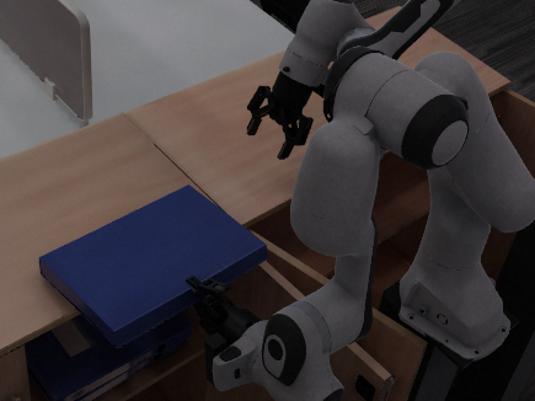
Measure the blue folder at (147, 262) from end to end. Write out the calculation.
Real span ≈ 32.1 cm
Edges: (73, 306), (228, 214)
Apparent span = sqrt((228 - 73)^2 + (306 - 214)^2) = 180 px
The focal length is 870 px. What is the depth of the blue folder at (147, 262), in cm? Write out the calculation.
Distance = focal length * real span / apparent span = 870 * 32.1 / 180 = 155.2 cm
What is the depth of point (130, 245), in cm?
154.4
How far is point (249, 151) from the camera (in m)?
1.880
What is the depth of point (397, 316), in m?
1.650
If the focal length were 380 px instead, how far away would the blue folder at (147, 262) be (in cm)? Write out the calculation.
Distance = focal length * real span / apparent span = 380 * 32.1 / 180 = 67.8 cm
